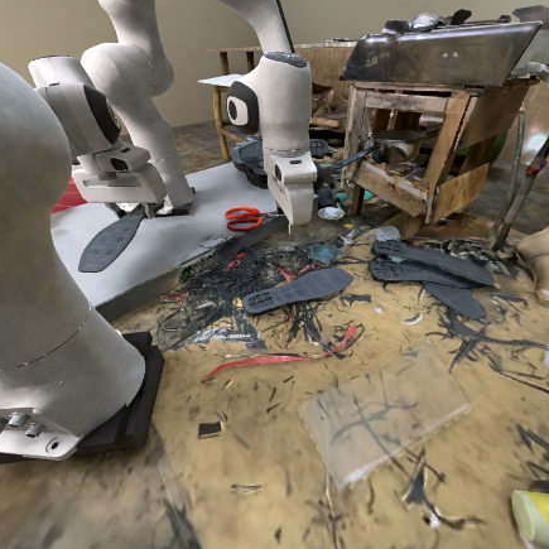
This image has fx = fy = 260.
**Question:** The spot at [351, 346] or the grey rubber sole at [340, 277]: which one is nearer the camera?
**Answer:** Comparing the spot at [351, 346] and the grey rubber sole at [340, 277], the smaller distance from the camera belongs to the spot at [351, 346].

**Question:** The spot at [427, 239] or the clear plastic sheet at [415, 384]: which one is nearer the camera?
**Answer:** Comparing the spot at [427, 239] and the clear plastic sheet at [415, 384], the smaller distance from the camera belongs to the clear plastic sheet at [415, 384].

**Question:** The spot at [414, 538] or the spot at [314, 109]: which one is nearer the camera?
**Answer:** Comparing the spot at [414, 538] and the spot at [314, 109], the smaller distance from the camera belongs to the spot at [414, 538].

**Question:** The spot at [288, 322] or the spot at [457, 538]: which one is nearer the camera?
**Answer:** Comparing the spot at [288, 322] and the spot at [457, 538], the smaller distance from the camera belongs to the spot at [457, 538].

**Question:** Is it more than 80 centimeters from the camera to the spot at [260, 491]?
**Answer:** no

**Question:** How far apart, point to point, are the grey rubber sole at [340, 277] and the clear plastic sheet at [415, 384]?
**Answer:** In the real scene, the grey rubber sole at [340, 277] and the clear plastic sheet at [415, 384] are separated by 29 centimeters, point to point.

